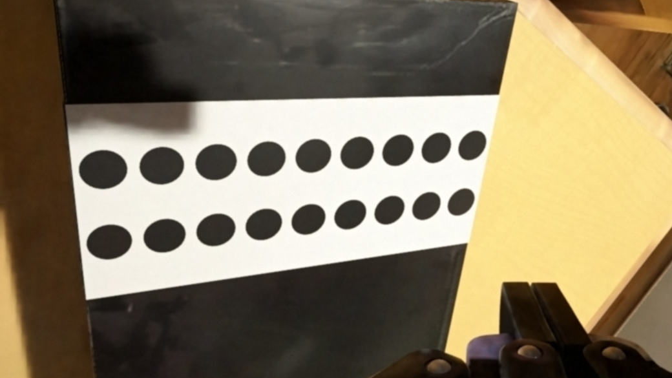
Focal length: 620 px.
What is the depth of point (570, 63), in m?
0.546
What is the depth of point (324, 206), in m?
0.344
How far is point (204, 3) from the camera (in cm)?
26.8
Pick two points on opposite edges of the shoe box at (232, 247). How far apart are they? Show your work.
Real size ≈ 22.8 cm
Edges: (76, 234), (462, 267)
Apparent size = √((462 − 76)² + (267 − 234)²) = 387 px
